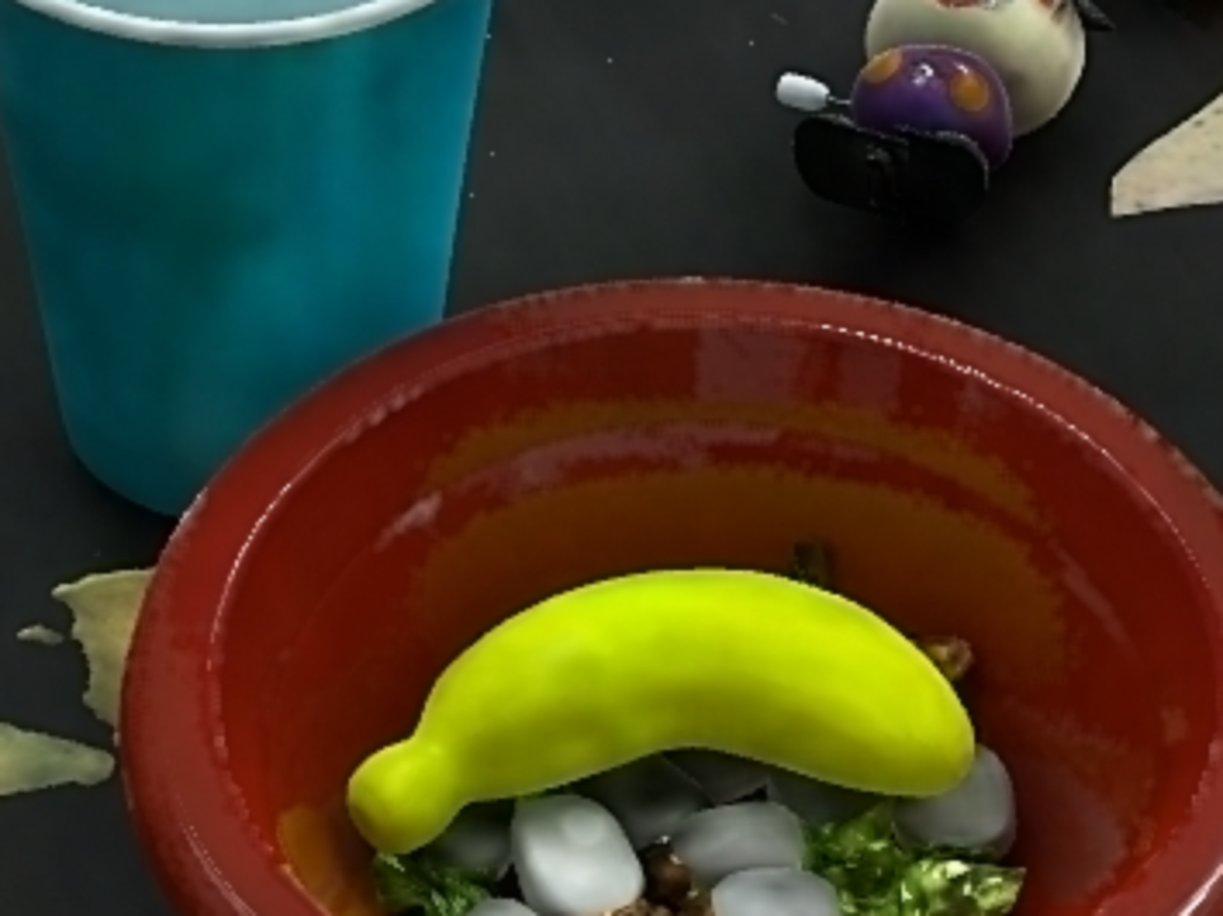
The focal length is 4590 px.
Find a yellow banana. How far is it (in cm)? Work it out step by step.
Location: (823, 710)
Endpoints: (418, 724), (935, 667)
Apparent span = sqrt((935 - 418)**2 + (724 - 667)**2) = 520 px
True span ~ 8.1 cm
Depth = focal length * true span / apparent span = 4590 * 8.1 / 520 = 71.5 cm
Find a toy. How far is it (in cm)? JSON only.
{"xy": [975, 19], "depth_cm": 85.5}
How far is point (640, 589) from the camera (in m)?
0.715
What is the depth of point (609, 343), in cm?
75.0
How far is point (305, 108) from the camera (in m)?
0.710
